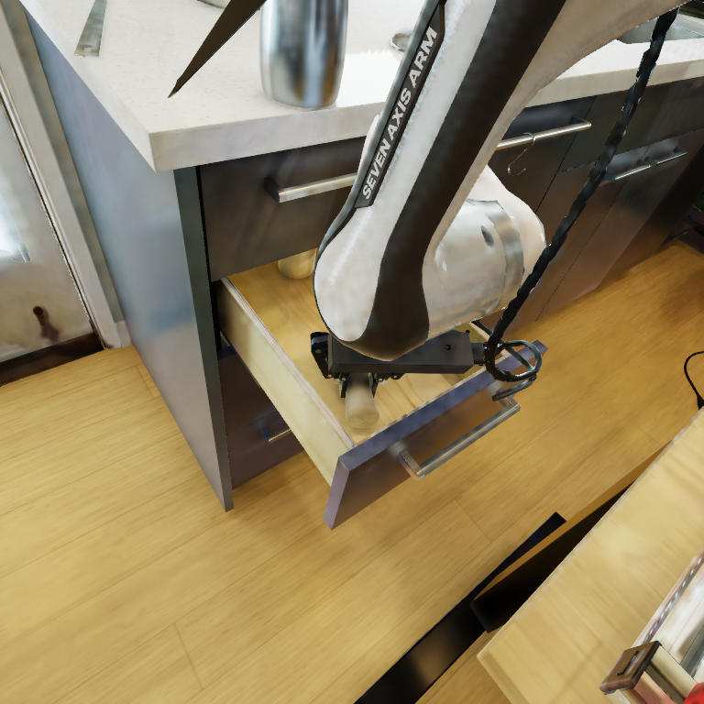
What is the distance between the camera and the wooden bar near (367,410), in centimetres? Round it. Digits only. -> 55
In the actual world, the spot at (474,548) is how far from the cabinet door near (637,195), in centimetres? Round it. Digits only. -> 108
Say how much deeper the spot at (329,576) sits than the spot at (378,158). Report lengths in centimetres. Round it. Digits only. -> 79
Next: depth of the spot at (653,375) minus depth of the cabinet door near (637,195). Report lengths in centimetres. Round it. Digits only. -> 33
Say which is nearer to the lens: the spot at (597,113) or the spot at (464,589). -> spot at (597,113)
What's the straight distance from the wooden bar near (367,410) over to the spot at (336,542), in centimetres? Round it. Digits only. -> 66
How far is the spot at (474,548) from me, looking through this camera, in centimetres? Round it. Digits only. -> 112
